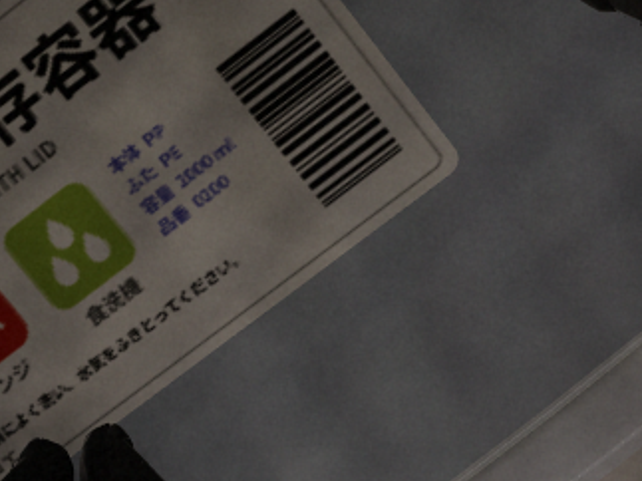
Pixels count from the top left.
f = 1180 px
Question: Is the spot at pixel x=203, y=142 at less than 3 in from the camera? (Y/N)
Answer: N.

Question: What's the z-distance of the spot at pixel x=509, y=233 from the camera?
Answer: The spot at pixel x=509, y=233 sits about 6.3 in away.

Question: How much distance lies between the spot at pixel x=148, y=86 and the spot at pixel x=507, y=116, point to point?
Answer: Around 1.8 in, point to point.

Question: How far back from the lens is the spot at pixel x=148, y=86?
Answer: The depth is 5.8 in.

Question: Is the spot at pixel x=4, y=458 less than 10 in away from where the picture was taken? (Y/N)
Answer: Y.

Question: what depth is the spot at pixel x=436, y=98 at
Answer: The camera is 6.1 in from the spot at pixel x=436, y=98.

